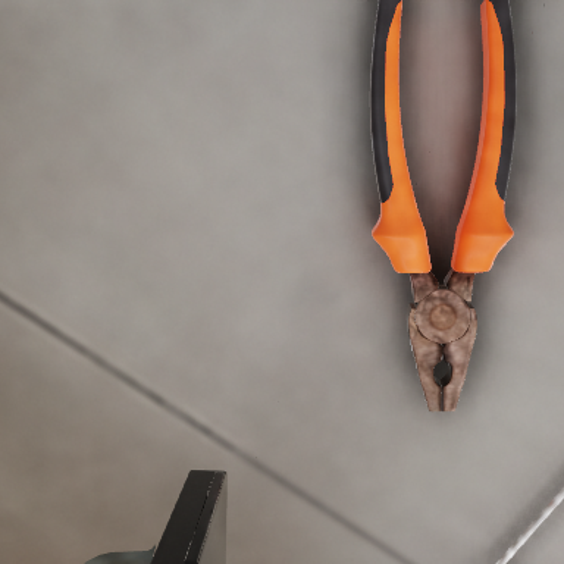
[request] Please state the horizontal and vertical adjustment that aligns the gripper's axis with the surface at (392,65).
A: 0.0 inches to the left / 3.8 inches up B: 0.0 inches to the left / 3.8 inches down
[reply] A
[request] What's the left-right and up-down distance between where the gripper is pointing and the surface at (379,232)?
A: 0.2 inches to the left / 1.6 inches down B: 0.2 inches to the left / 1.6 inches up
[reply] B
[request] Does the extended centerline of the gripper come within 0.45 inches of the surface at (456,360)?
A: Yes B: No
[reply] B
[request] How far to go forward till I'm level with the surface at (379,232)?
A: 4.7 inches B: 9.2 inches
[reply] A
